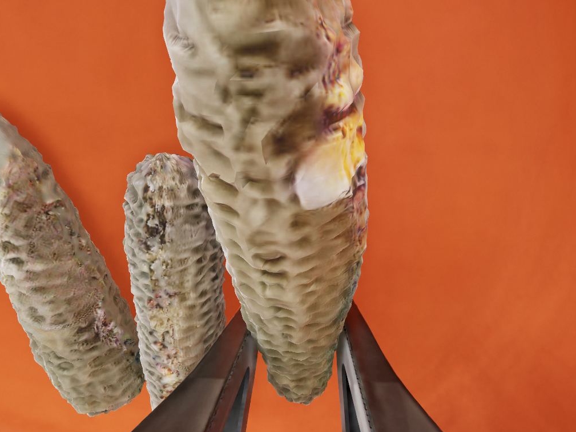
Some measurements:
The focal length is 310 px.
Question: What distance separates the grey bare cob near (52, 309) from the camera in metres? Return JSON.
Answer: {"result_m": 0.095}

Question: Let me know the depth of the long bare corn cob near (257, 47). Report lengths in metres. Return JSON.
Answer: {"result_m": 0.035}

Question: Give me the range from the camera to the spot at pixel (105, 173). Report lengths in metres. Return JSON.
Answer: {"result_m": 0.100}

